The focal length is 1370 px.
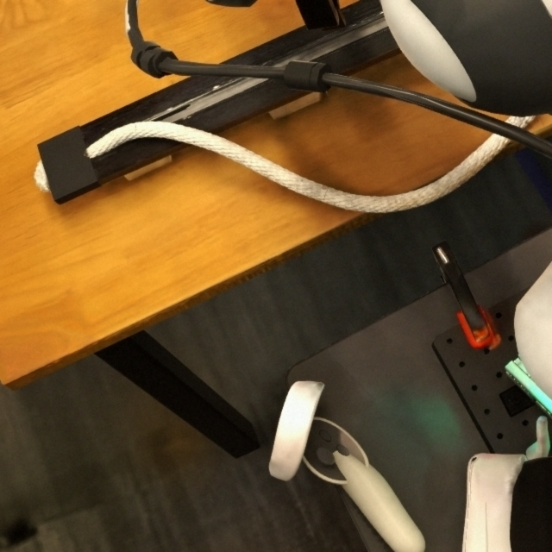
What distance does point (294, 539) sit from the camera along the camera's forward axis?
201.6 centimetres

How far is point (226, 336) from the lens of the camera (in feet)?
7.04

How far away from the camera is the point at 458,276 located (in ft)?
4.17

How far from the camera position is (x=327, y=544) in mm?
2001

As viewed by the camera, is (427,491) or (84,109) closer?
(427,491)

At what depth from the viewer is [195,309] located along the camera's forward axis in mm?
2176

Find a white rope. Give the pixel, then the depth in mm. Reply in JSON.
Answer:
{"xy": [334, 199], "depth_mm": 1353}

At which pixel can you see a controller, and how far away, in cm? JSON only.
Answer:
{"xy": [332, 456], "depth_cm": 123.7}

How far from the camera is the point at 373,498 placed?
4.018ft

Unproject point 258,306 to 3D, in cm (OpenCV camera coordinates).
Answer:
(-2.8, 4.8, 215.1)

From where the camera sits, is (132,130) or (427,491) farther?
(132,130)

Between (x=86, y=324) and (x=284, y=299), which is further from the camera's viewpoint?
(x=284, y=299)

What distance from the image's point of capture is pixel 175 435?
2.11m

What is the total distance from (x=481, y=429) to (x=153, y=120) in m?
0.46

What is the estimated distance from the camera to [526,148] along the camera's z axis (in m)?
2.12

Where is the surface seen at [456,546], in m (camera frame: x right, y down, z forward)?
(0.162, 0.243, 1.234)

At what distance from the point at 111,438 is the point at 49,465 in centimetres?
10.8

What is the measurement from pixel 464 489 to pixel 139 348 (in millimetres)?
477

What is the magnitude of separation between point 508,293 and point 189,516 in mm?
914
